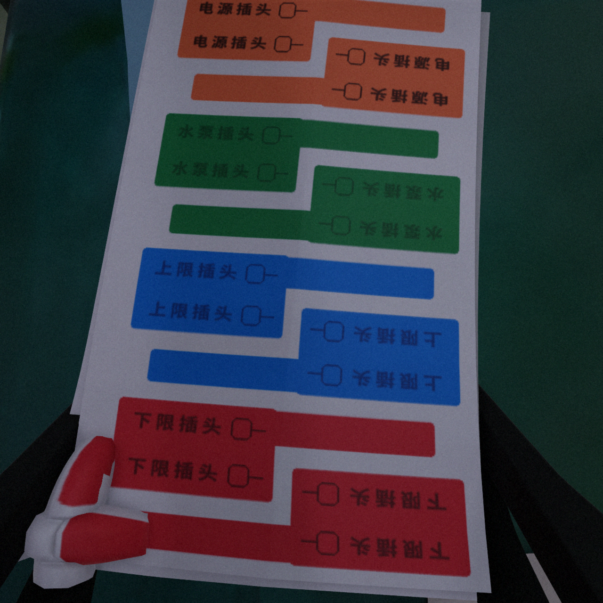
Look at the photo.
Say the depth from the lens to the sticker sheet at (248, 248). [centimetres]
~10.3 centimetres.
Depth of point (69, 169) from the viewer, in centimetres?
~28.0 centimetres.
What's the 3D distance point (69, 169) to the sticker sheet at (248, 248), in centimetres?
~22.8 centimetres.
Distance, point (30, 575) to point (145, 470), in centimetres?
~3.6 centimetres.
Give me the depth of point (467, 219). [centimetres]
~10.5 centimetres.
